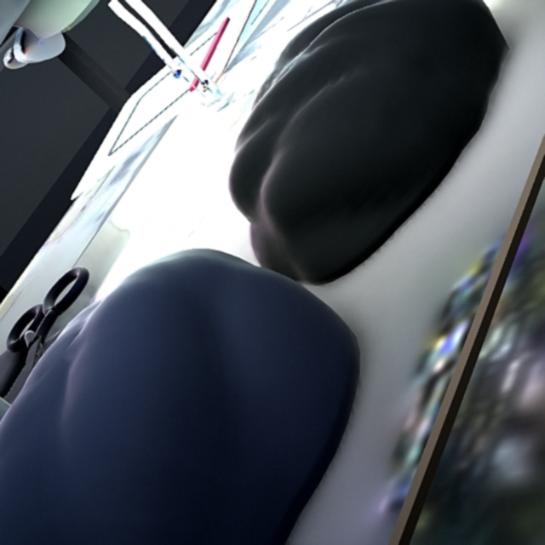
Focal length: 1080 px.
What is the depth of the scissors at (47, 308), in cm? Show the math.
Physical size ≈ 6.4 cm
Edges: (21, 350), (73, 268)
Size in the image = √((73 - 21)² + (350 - 268)²) = 97 px
Distance = focal length × physical size / size in the image = 1080 × 6.4 / 97 = 71.3 cm
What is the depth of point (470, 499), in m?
0.288
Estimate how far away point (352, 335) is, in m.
0.387
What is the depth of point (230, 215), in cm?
59.2
